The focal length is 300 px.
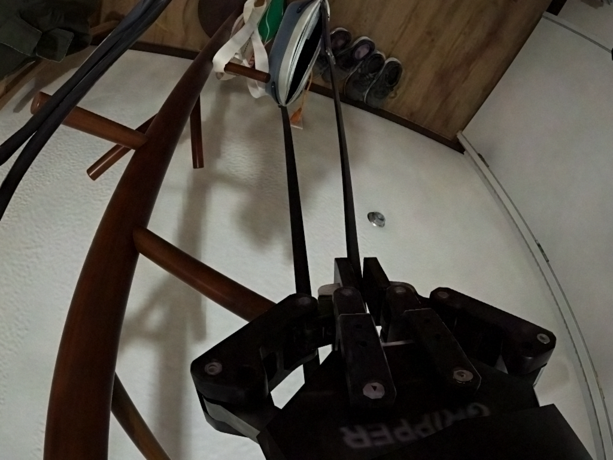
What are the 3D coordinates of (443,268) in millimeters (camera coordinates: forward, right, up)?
(820, 399, -112)

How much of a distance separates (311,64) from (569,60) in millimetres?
1426

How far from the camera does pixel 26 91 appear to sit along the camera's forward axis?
2.115 ft

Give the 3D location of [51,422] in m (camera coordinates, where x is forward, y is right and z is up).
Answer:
(0.098, -0.137, -0.103)

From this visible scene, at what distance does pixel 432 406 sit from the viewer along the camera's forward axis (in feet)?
0.218

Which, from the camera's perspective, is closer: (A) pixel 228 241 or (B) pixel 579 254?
(A) pixel 228 241

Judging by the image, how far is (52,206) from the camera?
479 millimetres

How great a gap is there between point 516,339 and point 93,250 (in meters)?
0.242

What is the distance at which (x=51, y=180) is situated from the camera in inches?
20.15

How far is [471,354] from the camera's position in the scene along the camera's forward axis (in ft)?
0.349

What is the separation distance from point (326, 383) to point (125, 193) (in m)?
0.215

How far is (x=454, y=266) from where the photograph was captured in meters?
0.847

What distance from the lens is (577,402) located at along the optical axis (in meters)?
0.659

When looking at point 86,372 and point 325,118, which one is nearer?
point 86,372

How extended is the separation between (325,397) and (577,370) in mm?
1339

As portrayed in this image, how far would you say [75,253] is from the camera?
17.65 inches

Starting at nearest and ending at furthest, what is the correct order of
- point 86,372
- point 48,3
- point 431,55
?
point 86,372
point 48,3
point 431,55
